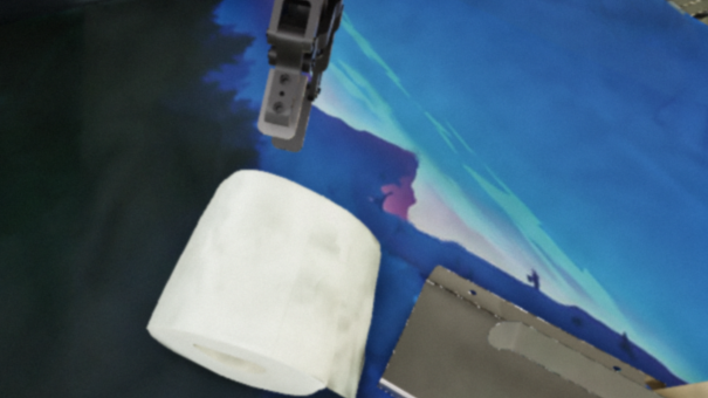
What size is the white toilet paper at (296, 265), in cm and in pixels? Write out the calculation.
Actual size ≈ 13.3 cm
Endpoints: (243, 382), (327, 199)
Size in the image = √((327 − 243)² + (382 − 199)²) = 201 px
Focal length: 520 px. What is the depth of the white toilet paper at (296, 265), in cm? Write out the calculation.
Distance = focal length × actual size / size in the image = 520 × 13.3 / 201 = 34.4 cm
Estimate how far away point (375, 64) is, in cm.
52.4
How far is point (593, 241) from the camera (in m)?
0.44
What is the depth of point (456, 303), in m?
0.40
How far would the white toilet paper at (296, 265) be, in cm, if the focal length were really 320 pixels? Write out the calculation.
Distance = focal length × actual size / size in the image = 320 × 13.3 / 201 = 21.2 cm
